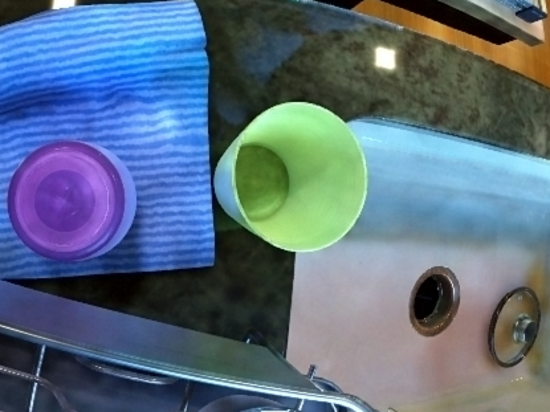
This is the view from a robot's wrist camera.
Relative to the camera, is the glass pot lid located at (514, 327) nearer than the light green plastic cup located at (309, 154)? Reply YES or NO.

NO.

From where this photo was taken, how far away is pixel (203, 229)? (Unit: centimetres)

27.7cm.

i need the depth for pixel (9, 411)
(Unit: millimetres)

226mm.

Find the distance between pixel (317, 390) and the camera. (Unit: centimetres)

18.8cm.

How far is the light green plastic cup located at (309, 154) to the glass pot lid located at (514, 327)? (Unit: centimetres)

64.3cm.

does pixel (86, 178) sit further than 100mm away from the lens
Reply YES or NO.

YES.

